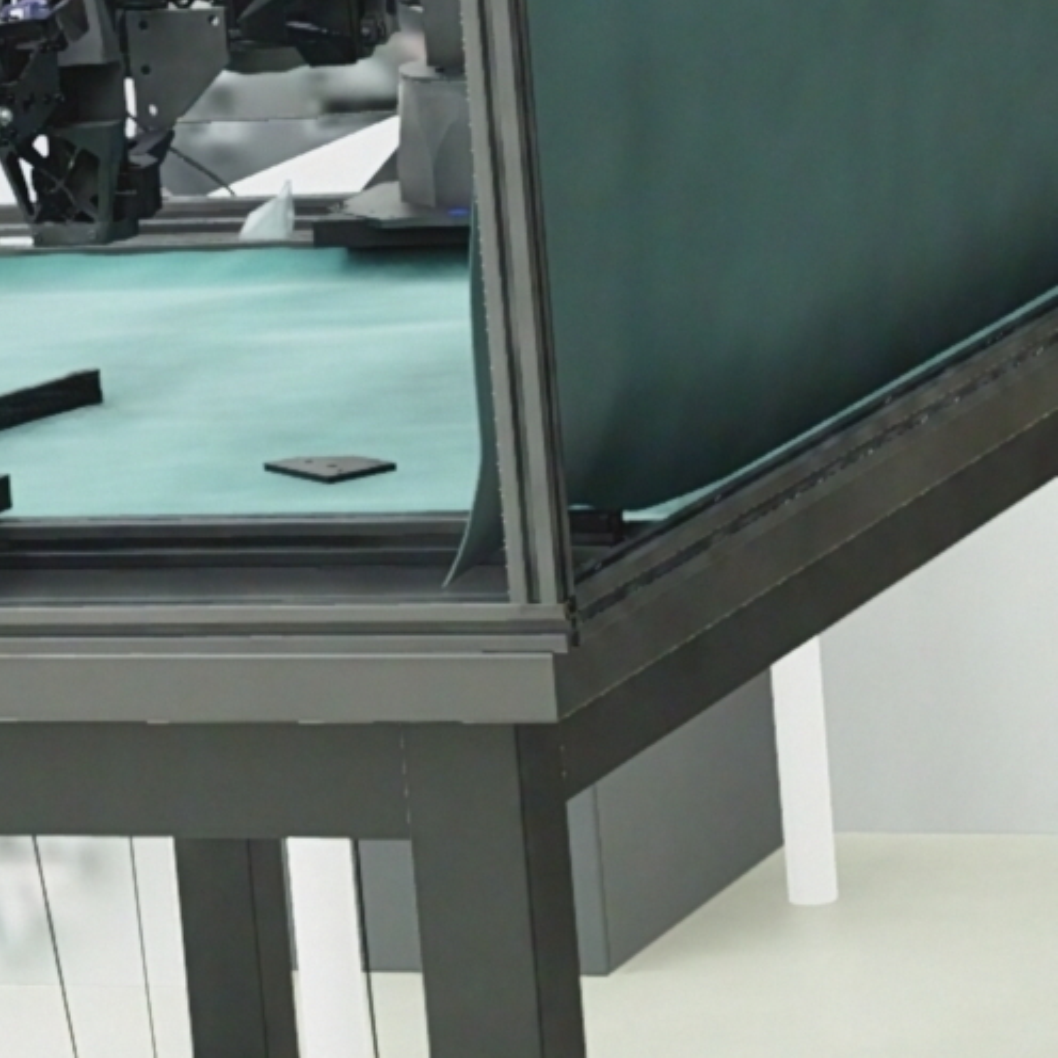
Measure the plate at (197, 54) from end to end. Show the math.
True size: about 5.4 cm
Opposite edges: (176, 8), (183, 116)
Size in the image = sqrt((183 - 176)^2 + (116 - 8)^2) = 108 px
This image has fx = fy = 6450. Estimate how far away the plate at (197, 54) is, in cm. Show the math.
Distance from the camera = focal length * true size / size in the image = 6450 * 5.4 / 108 = 322.5 cm
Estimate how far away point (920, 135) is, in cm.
303.1
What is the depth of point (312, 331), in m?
3.407
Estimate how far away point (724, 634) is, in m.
2.821
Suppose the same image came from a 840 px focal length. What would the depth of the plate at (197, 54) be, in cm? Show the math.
Distance from the camera = focal length * true size / size in the image = 840 * 5.4 / 108 = 42.0 cm
